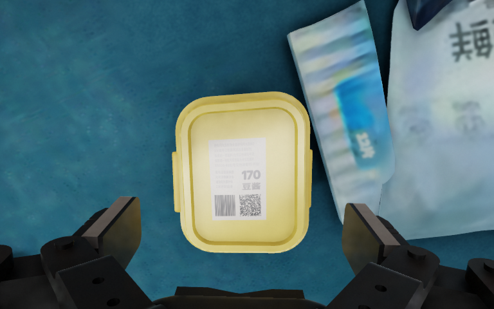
What is the forward (approach-axis) distance from the jaw tips to the surface at 183,39, in inches? Leave out the unit.
4.1
how far is the surface at 123,8 in front of gripper along the direction its pointing
Report lengths in inches. Leave out the unit.
4.1
What's the approach distance from the fingertips to the surface at 421,154, in inches? Leave out the unit.
3.5
Left or right of the gripper: the surface at 183,39?
left
left/right distance from the fingertips to the surface at 123,8
Report lengths in inches. Leave out the unit. Use signs: + is right.
-3.1
Which way, and how far, should the hand shift sideways to be centered on the surface at 421,154, in inches? Leave out the unit. Positive means right.
4.8
image from the wrist: is it up or down to get on the surface at 123,8
up
